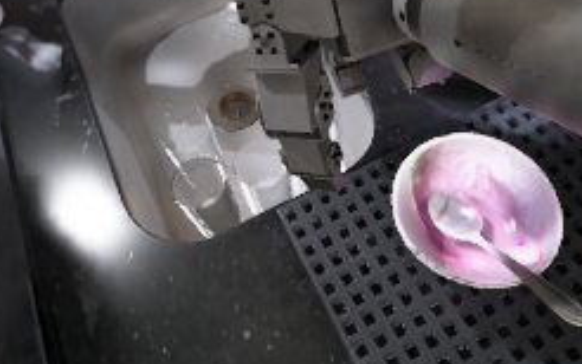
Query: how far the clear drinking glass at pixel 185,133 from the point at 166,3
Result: approximately 11 in
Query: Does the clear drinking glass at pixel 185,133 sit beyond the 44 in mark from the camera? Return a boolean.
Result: false
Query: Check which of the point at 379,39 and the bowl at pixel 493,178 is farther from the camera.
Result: the bowl at pixel 493,178
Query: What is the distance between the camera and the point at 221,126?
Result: approximately 28 in
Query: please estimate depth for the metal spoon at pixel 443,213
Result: approximately 18 in
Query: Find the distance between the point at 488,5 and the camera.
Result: approximately 6 in
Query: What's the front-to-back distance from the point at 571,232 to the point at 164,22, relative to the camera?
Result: approximately 13 in
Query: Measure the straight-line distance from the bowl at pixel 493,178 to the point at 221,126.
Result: approximately 15 in
